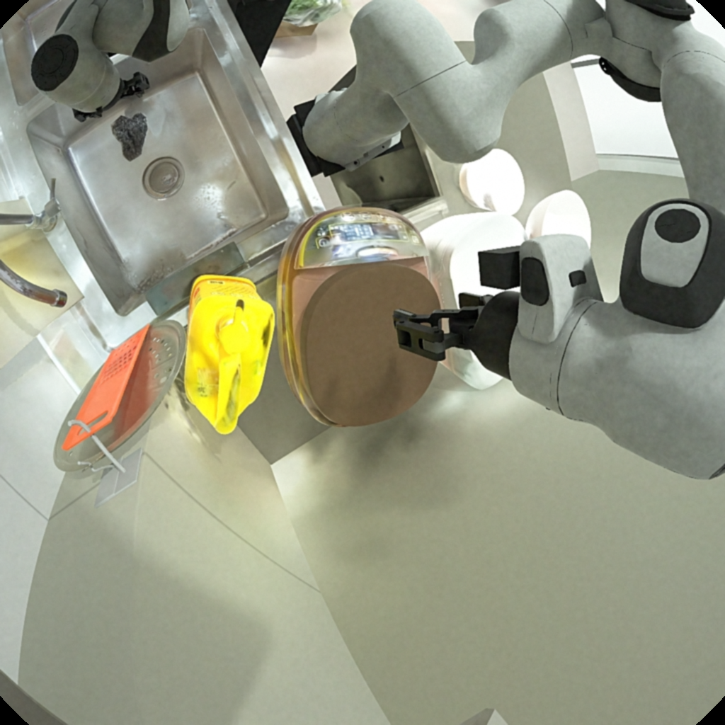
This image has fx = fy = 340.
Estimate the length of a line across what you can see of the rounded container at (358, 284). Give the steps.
Real size ≈ 35.9 cm
Edges: (358, 207), (358, 426)
Size in pixels = 426 − 207 = 219 px
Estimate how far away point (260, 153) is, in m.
0.571
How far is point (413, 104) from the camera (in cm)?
31.8
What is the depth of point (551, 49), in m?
0.240
